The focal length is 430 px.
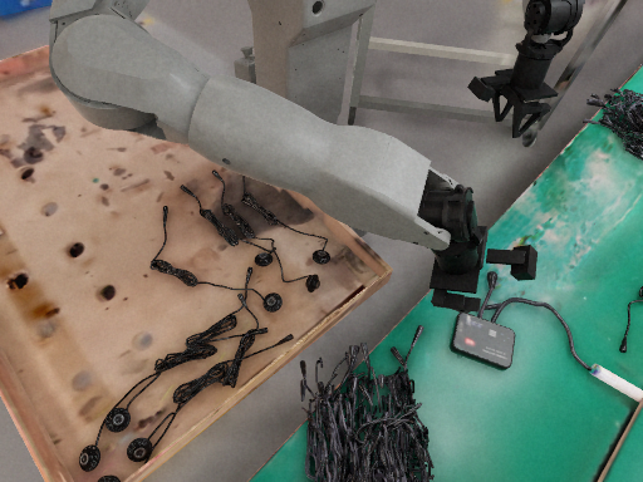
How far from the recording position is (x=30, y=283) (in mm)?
892

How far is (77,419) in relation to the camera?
76.9 centimetres

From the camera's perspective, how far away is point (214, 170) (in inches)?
42.04

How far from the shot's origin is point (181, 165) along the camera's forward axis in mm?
1085

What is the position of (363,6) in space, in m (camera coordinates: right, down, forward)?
(0.087, -0.482, 0.894)

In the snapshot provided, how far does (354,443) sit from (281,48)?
79.6 cm

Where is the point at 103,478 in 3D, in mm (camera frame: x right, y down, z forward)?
(-350, 383, 699)

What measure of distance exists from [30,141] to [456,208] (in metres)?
1.063

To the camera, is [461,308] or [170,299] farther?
[170,299]

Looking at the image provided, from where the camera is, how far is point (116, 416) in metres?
0.753

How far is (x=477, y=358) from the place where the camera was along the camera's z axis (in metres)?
0.735

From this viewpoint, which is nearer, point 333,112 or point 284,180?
point 284,180

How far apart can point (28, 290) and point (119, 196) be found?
275 mm

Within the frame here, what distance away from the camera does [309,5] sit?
81.3 centimetres

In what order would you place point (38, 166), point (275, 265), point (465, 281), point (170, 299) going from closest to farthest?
point (465, 281) < point (170, 299) < point (275, 265) < point (38, 166)

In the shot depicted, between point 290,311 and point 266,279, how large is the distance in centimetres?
9.1

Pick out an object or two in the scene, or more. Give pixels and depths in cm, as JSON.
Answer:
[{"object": "black control box", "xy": [467, 333], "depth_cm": 75.4}, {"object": "black cable", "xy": [274, 300], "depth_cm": 88.4}]

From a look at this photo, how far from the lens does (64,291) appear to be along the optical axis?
35.01 inches
